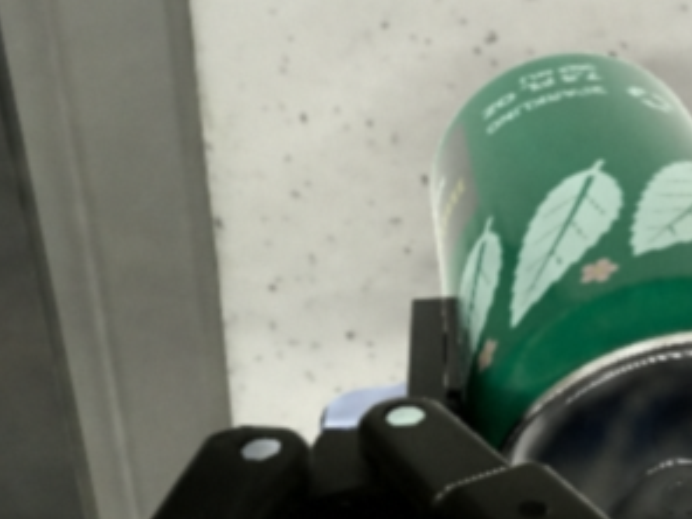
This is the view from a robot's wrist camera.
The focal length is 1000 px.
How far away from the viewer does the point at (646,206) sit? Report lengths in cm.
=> 14.2 cm
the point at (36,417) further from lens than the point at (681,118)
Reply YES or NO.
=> YES
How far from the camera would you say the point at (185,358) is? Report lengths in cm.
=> 29.5 cm
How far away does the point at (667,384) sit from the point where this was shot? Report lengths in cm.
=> 12.4 cm
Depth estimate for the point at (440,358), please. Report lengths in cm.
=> 14.1 cm
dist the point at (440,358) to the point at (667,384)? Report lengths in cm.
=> 3.2 cm
